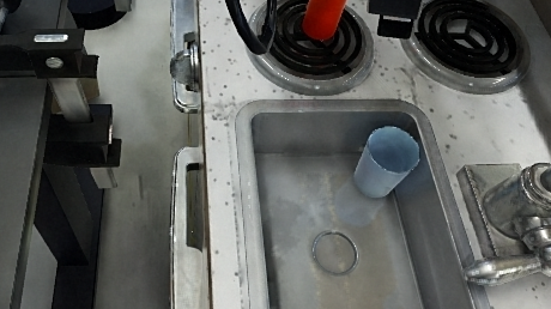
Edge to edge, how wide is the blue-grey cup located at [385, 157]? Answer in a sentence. For the blue-grey cup located at [385, 157], the width is 4.5 centimeters.
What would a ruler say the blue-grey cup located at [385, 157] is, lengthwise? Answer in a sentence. The maximum extent of the blue-grey cup located at [385, 157] is roughly 7.4 centimeters.
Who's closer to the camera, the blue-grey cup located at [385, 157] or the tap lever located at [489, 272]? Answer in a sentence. In the depth comparison of the blue-grey cup located at [385, 157] and the tap lever located at [489, 272], the closer one is the tap lever.
